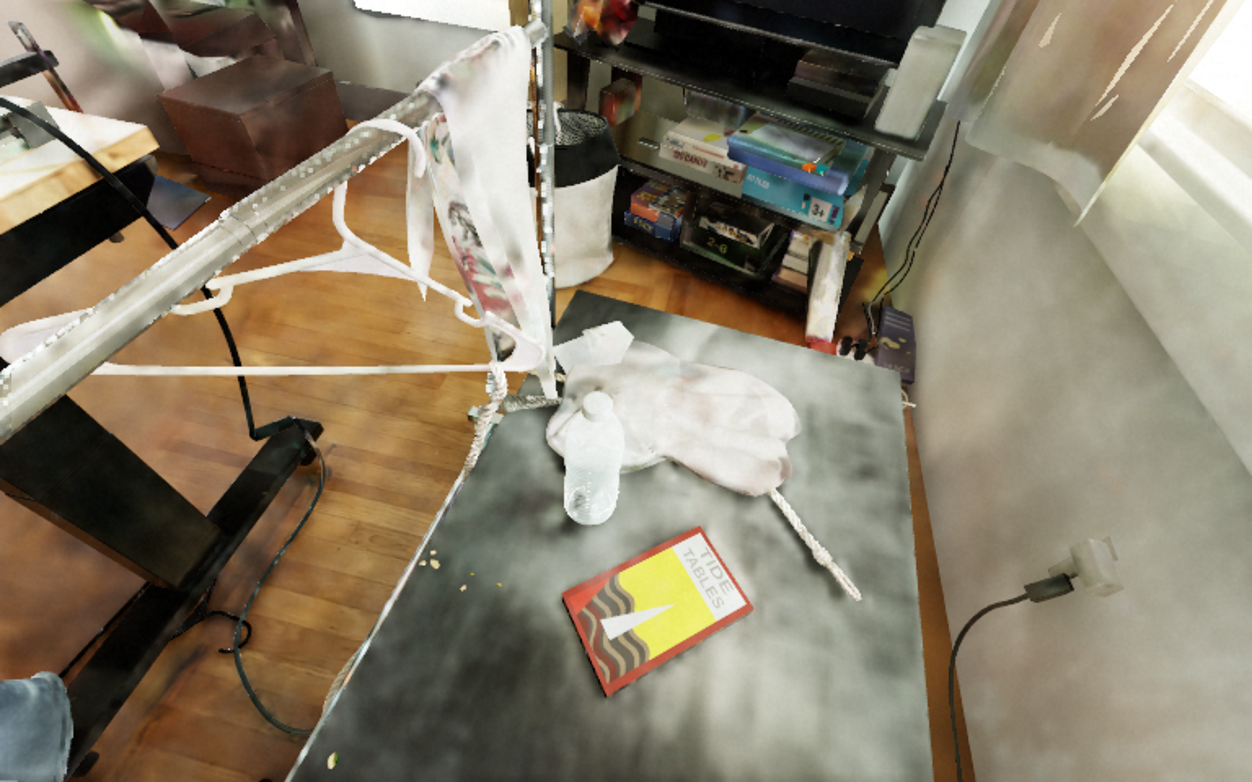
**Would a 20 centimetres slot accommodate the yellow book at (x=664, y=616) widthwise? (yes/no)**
yes

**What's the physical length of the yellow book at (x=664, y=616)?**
Looks like 17.9 centimetres.

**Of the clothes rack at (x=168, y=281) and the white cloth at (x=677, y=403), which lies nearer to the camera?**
Going with the clothes rack.

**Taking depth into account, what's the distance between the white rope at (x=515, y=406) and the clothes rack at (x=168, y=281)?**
The distance is about 48.6 centimetres.

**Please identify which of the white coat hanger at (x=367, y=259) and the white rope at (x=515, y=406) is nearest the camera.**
The white coat hanger is closer to the camera.

